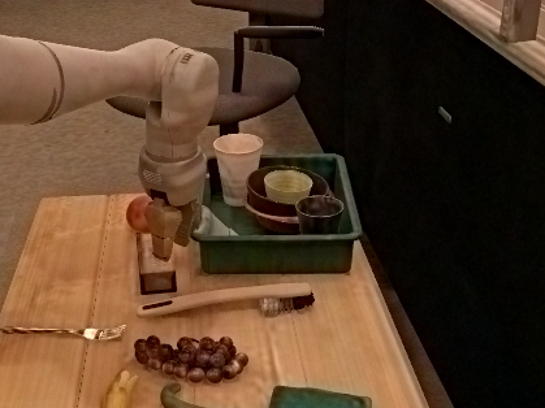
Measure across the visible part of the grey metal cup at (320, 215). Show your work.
Physical size ≈ 7.0 cm
Edge pixels: (298, 215), (342, 215)
Size in the image = 342 − 298 = 44 px
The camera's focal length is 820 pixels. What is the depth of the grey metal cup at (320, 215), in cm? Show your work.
Depth = focal length × physical size / size in the image = 820 × 7.0 / 44 = 130.5 cm
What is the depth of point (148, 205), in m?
1.168
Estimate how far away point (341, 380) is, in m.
1.088
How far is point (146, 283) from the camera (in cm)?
128.6
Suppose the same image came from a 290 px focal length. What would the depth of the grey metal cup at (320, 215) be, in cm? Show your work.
Depth = focal length × physical size / size in the image = 290 × 7.0 / 44 = 46.1 cm
